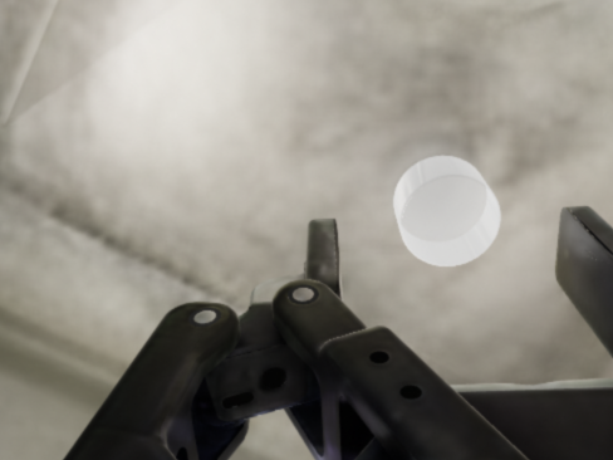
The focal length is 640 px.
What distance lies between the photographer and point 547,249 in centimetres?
20.9

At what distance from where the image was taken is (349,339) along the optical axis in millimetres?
100

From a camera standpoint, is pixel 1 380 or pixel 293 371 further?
pixel 1 380

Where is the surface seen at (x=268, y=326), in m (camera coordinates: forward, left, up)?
(0.123, 0.007, -0.018)

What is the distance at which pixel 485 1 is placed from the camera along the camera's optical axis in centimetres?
17.7

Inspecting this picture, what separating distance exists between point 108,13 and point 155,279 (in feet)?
0.275

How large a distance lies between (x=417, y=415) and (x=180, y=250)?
0.140 meters

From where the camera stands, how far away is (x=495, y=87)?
0.187 m

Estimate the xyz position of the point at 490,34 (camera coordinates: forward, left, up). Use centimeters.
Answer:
(18.1, -5.3, 5.6)

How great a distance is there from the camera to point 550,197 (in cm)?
20.1

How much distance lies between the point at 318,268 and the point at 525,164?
0.093m

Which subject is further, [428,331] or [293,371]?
[428,331]

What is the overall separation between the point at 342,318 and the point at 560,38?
0.118 meters

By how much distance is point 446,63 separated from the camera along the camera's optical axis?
0.185 metres

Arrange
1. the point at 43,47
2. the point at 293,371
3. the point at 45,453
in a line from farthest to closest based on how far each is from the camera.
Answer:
the point at 43,47
the point at 45,453
the point at 293,371

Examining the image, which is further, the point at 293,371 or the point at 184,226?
the point at 184,226

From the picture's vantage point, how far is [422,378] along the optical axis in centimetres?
9.0

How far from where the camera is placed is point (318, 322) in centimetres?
11.3

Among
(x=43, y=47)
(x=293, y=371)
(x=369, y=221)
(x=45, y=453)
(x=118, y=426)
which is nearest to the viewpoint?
(x=118, y=426)

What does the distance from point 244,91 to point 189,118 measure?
0.019 metres

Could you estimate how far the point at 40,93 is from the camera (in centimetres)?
19.1

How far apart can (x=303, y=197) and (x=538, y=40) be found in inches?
3.31

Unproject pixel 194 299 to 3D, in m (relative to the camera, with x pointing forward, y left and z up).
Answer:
(0.214, 0.037, -0.023)
